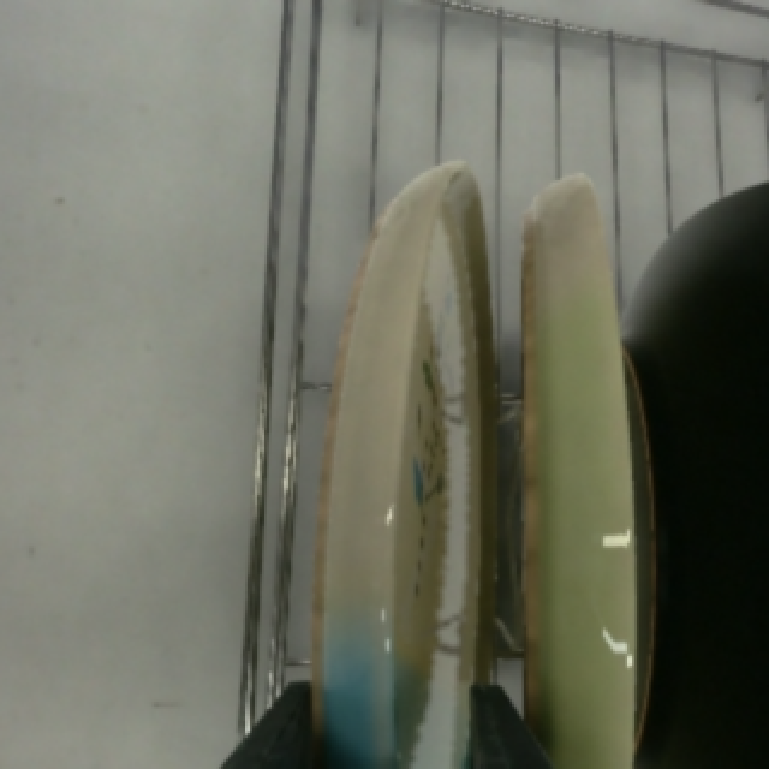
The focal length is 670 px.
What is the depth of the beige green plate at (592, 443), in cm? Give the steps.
Actual span ≈ 1.9 cm
Edges: (521, 471), (631, 471)
Span in pixels = 631 − 521 = 110 px
Distance from the camera = focal length × actual span / span in pixels = 670 × 1.9 / 110 = 11.6 cm
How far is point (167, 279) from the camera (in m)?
0.30
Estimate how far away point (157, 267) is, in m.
0.30
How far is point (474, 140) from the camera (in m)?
0.34
